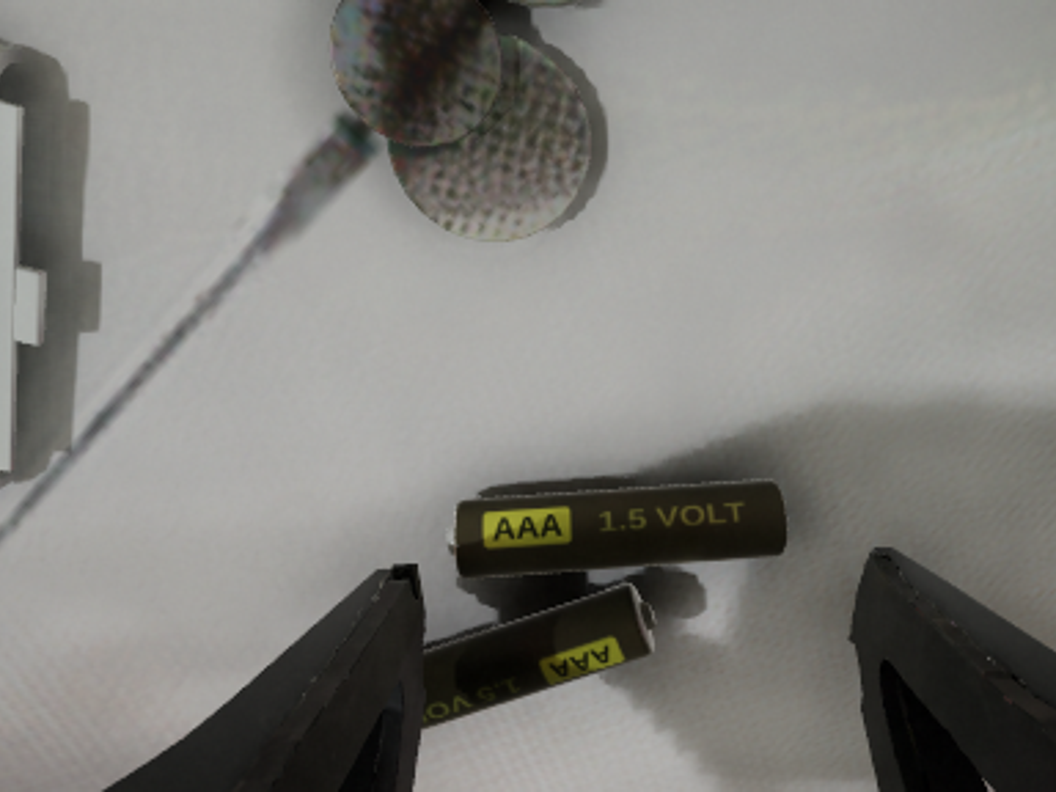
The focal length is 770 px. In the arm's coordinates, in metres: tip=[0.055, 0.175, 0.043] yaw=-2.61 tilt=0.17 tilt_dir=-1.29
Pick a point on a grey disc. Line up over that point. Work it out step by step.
Grey disc: at (408, 67)
Spot straight below the gripper: (630, 546)
Gap right in the image ≈ -0.024 m
Gap up in the image ≈ 0.064 m
Image right, in the arm's axes = (cos(yaw), sin(yaw)) = (cos(-2.61), sin(-2.61)) = (-0.862, -0.507)
Image up, in the arm's axes = (-sin(yaw), cos(yaw)) = (0.507, -0.862)
Move = gap right × image right + gap up × image up = -0.024 × (-0.862, -0.507) + 0.064 × (0.507, -0.862) = (0.053, -0.043) m
Goal = tip + move = (0.055, 0.175) + (0.053, -0.043) = (0.108, 0.132) m
Length of the move = √(0.053² + (-0.043)²) = 0.068 m
Already lined up (within 0.02 m)? 0.068 ≥ 0.02, so no
